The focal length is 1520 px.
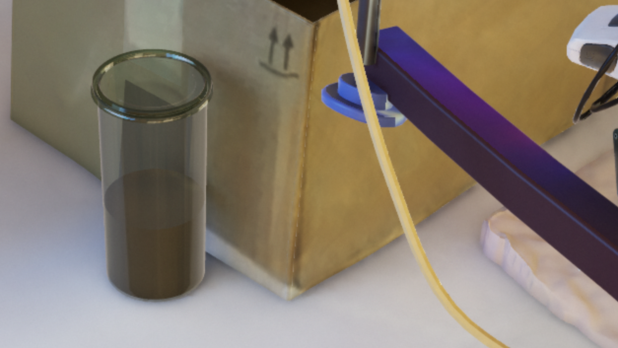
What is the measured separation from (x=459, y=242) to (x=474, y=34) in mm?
183

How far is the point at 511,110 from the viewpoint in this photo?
1365 millimetres

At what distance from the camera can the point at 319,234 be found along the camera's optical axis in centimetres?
122.2

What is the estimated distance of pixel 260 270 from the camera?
124.8 cm

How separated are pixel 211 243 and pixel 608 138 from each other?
41.6cm

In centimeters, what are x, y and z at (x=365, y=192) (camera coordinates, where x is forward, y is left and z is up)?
(123.9, -4.6, -1.5)

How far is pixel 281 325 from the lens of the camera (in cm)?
121.8

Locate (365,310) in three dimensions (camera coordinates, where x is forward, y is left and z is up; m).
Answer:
(1.239, -0.046, -0.111)

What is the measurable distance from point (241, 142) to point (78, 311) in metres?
0.19

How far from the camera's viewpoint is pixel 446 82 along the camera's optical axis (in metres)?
0.65

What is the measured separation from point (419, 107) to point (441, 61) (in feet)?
1.95

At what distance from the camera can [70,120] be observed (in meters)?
1.37

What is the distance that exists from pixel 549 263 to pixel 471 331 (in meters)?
0.68

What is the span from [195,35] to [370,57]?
53.9 cm

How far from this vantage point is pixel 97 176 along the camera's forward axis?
136.6 cm

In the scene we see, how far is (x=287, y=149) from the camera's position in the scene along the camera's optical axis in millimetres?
1159

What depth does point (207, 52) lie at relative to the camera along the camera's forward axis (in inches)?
46.83

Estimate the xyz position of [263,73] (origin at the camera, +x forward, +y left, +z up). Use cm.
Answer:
(114.7, 3.4, 7.6)
